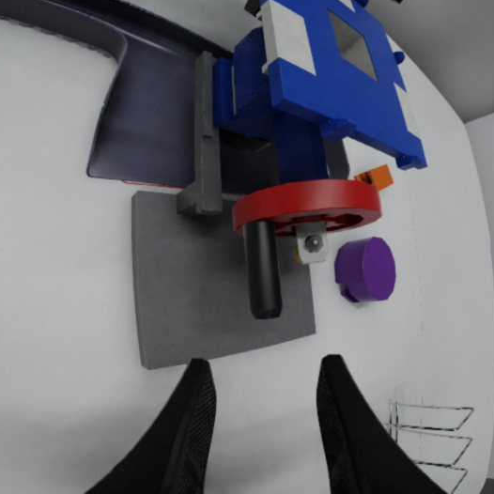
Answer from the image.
how far ahead of the gripper tips is the blue mechanical apparatus along its axis
Use a full sentence.
Answer:
To be level with the blue mechanical apparatus, the gripper must still advance 0.034 metres.
how far ahead of the gripper tips is the cap along its axis
Use a full sentence.
Answer:
Only counting the approach direction, the cap is forward of the fingertip plane by 0.149 metres.
Shift needed to aim at the handwheel, excluding any forward motion? Use a full sentence.
Answer:
Getting the TCP in line with the handwheel takes 0.001 metres left and 0.014 metres up.
